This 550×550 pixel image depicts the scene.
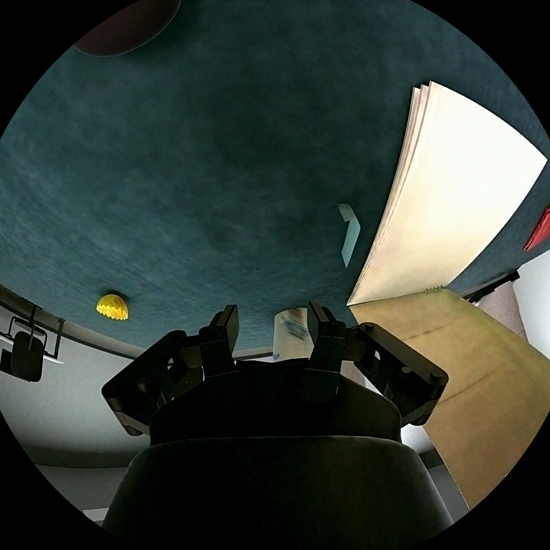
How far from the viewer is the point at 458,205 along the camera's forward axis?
137 millimetres

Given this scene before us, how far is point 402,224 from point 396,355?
129mm

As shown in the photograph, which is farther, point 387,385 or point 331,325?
point 331,325

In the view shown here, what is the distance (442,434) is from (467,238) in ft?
0.721

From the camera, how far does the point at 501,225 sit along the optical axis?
0.162 meters

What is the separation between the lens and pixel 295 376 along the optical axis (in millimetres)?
72

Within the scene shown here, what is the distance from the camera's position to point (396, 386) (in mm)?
66

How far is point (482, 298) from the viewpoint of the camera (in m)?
0.362

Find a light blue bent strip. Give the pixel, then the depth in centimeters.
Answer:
(355, 229), 15.5 centimeters

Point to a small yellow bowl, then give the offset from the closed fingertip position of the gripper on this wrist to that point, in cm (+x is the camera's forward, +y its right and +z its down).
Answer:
(113, 302), offset (5.9, -20.1, 0.3)

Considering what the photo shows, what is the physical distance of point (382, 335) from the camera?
0.304 feet

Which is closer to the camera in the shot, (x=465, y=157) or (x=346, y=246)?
(x=465, y=157)

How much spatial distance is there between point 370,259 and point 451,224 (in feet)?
0.329

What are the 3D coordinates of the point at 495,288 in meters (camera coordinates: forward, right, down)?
(0.330, 0.568, 0.034)

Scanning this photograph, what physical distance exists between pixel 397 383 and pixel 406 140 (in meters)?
0.135

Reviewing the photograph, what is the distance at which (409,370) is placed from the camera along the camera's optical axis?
0.064m

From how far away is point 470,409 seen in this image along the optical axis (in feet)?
0.326

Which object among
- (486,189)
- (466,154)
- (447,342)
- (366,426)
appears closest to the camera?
(366,426)

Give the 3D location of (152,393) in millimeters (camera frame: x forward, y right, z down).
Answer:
(67, -50, 48)
